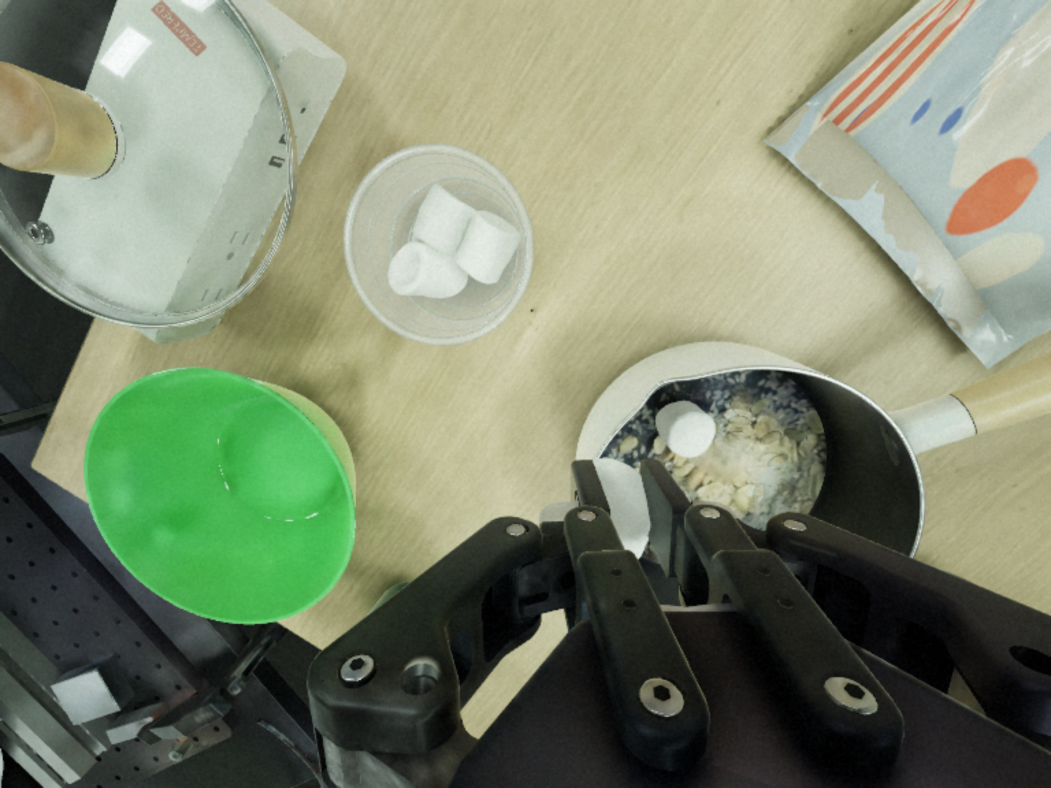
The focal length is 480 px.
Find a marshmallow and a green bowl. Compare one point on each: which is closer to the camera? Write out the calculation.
Marshmallow: at (676, 431), depth: about 27.1 cm
Green bowl: at (199, 524), depth: about 31.9 cm
Depths: 27.1 < 31.9
Answer: marshmallow
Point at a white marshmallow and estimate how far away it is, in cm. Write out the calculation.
Location: (427, 268)
Edges: (426, 296), (430, 246)
Apparent size = sqrt((430 - 426)^2 + (296 - 246)^2) = 50 px
True size: about 2.7 cm
Distance = focal length * true size / apparent size = 480 * 2.7 / 50 = 25.9 cm
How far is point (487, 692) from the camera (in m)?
0.376
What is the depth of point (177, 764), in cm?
45.3
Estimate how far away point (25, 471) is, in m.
0.382
